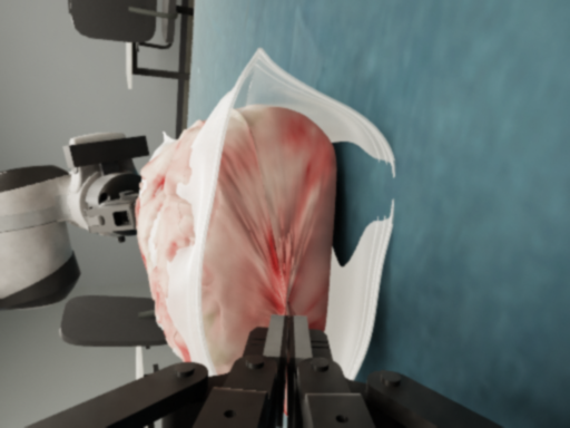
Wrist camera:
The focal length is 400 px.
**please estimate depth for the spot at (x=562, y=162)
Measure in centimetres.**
10.3 cm

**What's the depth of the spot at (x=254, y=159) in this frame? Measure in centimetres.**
18.1 cm

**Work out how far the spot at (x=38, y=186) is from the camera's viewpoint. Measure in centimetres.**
50.3 cm

